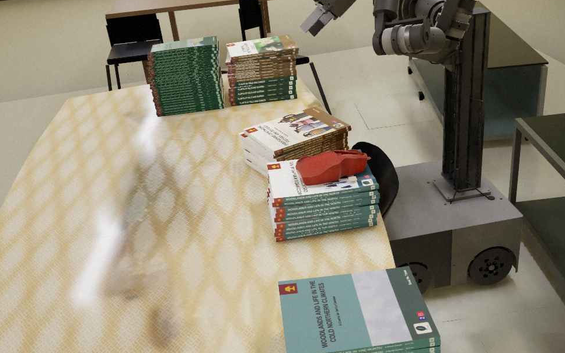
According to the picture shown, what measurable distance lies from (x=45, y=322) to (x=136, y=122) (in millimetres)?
1168

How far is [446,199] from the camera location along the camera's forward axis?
2.46m

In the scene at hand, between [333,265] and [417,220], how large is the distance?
3.165 feet

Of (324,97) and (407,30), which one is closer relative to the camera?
(407,30)

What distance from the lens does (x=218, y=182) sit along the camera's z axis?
1.92m

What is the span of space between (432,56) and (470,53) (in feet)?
0.47

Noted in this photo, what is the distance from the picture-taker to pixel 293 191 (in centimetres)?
157.6

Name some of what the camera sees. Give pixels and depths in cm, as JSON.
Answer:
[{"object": "teal textbook", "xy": [364, 326], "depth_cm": 111.6}, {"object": "green textbook", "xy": [160, 48], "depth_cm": 249.6}]

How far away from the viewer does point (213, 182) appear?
6.325ft

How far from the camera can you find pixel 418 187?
2.58 meters

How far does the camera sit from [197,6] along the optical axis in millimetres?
4251

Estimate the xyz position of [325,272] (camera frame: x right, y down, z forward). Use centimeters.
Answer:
(10.3, 23.1, 146.6)

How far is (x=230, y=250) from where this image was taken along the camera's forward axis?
1.59 meters

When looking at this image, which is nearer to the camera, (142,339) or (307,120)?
(142,339)

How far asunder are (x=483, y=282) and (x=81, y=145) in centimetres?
166.0

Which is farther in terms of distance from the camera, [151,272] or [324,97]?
[324,97]

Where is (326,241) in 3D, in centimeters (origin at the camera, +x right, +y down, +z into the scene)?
(11.4, 16.8, 157.9)

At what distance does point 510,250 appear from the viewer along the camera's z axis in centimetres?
247.5
